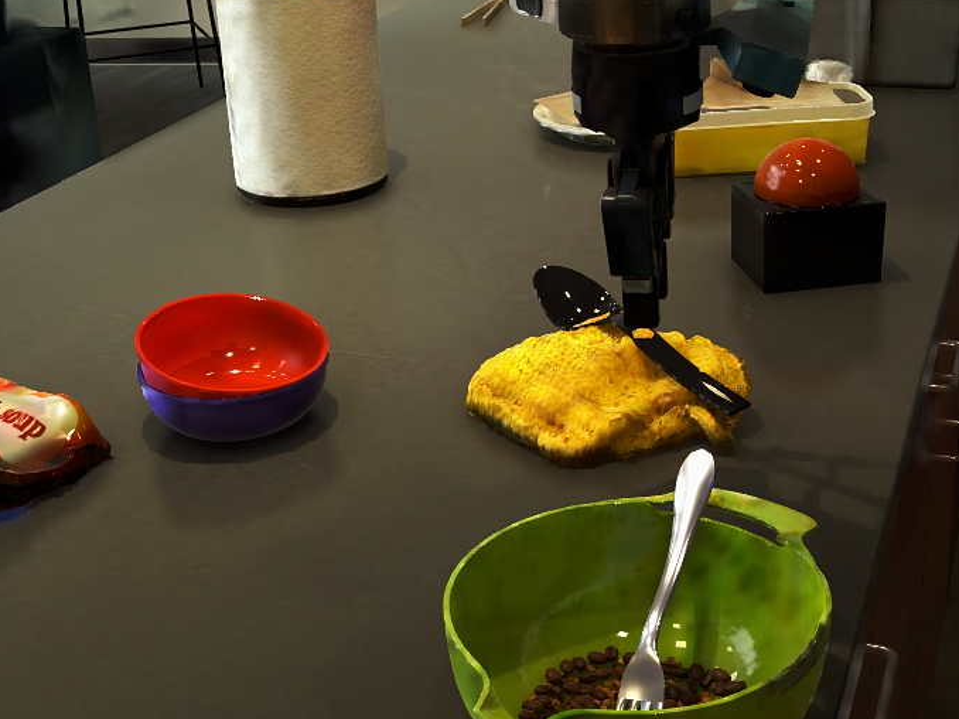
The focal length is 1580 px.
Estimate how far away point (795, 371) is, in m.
1.20
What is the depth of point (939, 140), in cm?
173.7
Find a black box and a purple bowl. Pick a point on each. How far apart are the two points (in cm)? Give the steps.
Black box: pixel (812, 239), depth ≈ 133.1 cm
Purple bowl: pixel (276, 415), depth ≈ 110.8 cm
Gap in the image plane ≈ 43.6 cm
Depth gap = 133.1 - 110.8 = 22.3 cm
Distance = sqrt(gap in the image plane^2 + depth gap^2) = sqrt(43.6^2 + 22.3^2) = 49.0 cm
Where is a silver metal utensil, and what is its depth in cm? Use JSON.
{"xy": [647, 694], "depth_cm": 77.4}
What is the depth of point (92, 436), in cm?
110.0
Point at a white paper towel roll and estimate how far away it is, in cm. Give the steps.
Pixel: (335, 118)
Edge pixels: (225, 87), (381, 75)
Span in pixels = sqrt((381 - 225)^2 + (87 - 75)^2) = 156 px
Actual span ≈ 15.8 cm
Depth = focal length * actual span / span in pixels = 1580 * 15.8 / 156 = 160.0 cm
